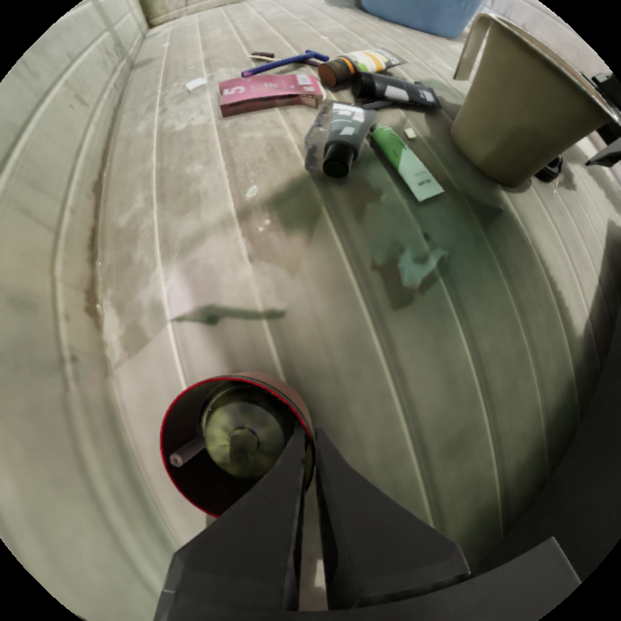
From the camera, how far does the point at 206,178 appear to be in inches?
7.44

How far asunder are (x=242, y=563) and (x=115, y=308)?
0.647 ft

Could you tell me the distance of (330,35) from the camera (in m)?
0.268

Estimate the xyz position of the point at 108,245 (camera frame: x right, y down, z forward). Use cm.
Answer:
(-17.1, -5.5, 17.4)

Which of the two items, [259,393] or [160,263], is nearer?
[259,393]

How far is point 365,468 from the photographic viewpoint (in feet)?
0.487

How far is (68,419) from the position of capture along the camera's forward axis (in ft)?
0.313

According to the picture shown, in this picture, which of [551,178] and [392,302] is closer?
[392,302]

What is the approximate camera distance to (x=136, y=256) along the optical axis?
0.173 m

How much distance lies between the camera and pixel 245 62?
0.237 meters

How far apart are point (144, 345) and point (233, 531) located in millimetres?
161

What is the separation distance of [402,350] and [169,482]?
18.6 centimetres

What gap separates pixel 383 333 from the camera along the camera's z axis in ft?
0.550

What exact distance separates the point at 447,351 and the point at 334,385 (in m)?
0.083

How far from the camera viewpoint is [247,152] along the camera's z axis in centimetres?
19.6

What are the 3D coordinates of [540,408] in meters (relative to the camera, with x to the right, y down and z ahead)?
(0.201, 0.086, 0.158)

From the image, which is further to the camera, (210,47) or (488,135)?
(210,47)
